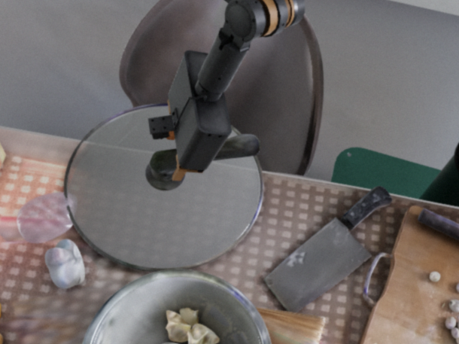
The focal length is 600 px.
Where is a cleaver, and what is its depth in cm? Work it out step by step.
Pixel: (338, 259)
Opposite edges: (319, 230), (353, 270)
Apparent span = √((353 − 319)² + (270 − 230)²) = 52 px
True span ≈ 8.6 cm
Depth = focal length × true span / apparent span = 600 × 8.6 / 52 = 99.2 cm
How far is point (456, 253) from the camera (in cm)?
99.3
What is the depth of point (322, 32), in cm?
217.4
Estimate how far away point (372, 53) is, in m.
2.16
